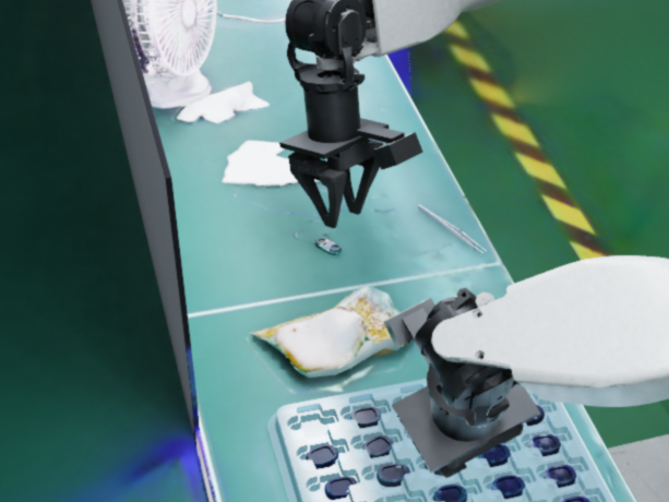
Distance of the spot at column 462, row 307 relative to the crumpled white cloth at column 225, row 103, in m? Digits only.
0.86
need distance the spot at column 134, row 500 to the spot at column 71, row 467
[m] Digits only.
0.07
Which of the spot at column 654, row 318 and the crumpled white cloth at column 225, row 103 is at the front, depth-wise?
spot at column 654, row 318
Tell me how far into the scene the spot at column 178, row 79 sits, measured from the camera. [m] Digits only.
1.71
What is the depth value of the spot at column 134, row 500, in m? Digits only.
1.17
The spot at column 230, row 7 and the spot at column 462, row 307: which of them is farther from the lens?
spot at column 230, row 7
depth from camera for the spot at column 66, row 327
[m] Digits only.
1.36
